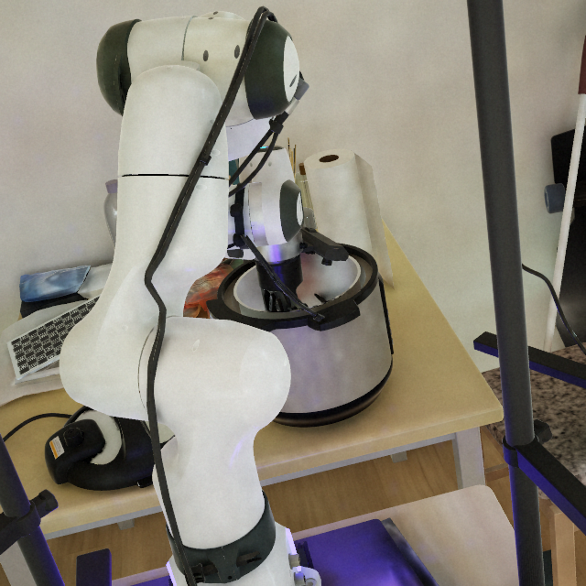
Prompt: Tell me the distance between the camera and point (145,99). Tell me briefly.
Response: Depth: 0.85 metres.

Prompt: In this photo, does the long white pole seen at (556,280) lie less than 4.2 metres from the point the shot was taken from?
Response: yes

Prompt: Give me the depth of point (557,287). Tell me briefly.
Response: Maybe 2.08 metres.

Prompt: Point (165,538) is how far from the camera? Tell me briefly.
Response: 2.43 metres from the camera.

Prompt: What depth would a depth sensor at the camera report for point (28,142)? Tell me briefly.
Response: Approximately 2.04 metres.

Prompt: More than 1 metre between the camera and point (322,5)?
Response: yes

